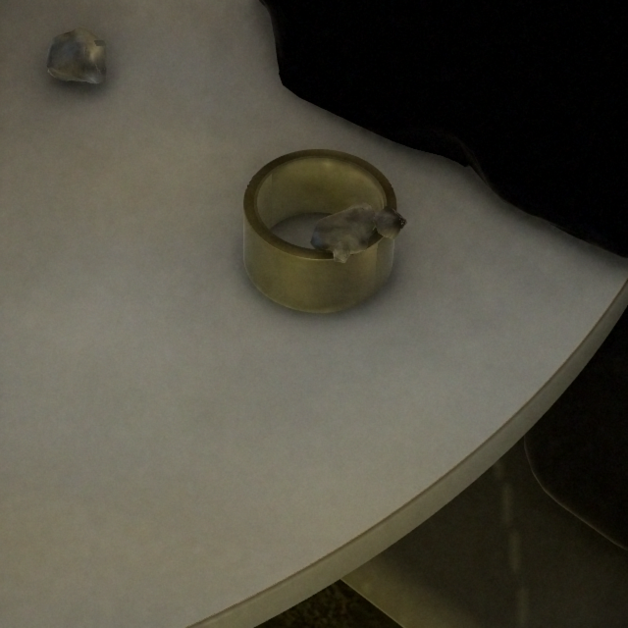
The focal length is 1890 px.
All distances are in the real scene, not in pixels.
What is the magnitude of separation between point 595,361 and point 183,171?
11.64 inches

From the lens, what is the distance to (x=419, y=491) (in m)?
1.078

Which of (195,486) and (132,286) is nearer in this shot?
(195,486)

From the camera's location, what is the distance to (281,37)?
1.290m

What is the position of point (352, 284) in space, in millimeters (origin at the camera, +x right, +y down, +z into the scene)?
(23, -18, 1147)

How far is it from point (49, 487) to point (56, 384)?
74mm

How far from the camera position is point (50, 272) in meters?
1.178

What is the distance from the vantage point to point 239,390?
112.2 cm

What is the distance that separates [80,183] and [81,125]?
54 millimetres

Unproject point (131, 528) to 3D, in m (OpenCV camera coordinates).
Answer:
(-0.102, 0.120, 1.057)

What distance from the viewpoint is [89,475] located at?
107.9cm

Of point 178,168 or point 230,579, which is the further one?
point 178,168

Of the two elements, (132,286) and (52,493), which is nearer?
(52,493)

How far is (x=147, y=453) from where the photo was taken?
1090 millimetres

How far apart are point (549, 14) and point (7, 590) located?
0.489m

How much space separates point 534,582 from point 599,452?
0.419ft

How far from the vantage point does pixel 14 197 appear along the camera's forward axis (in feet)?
3.999

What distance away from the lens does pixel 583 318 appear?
116.5cm

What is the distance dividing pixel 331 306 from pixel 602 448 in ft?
0.766

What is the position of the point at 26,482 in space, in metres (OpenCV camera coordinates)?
(-0.163, 0.095, 1.075)

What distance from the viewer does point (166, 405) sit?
3.651 feet

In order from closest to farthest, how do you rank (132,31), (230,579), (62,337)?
1. (230,579)
2. (62,337)
3. (132,31)

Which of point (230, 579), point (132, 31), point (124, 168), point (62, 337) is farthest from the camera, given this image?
point (132, 31)
